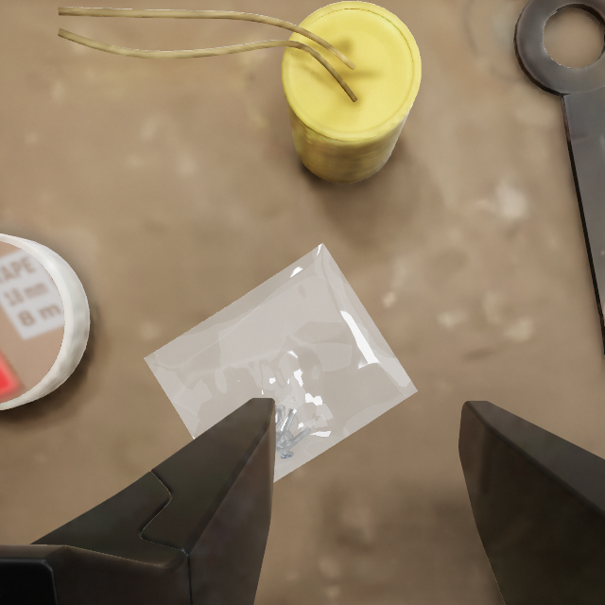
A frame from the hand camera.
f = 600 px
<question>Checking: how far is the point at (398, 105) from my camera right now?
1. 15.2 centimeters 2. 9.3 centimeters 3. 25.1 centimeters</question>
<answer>1</answer>
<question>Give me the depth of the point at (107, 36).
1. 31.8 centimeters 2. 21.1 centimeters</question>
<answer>2</answer>
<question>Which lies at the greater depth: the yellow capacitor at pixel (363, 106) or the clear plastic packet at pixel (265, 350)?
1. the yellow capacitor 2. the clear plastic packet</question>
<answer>2</answer>
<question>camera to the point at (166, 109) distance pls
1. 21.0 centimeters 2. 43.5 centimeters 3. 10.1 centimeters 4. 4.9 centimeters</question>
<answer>1</answer>
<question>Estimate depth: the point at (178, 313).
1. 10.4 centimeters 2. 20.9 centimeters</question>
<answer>2</answer>
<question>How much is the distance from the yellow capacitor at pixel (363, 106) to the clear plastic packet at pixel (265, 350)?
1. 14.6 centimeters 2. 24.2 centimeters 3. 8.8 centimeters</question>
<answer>3</answer>
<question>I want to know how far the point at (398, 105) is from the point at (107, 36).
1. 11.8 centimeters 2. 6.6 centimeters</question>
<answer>1</answer>
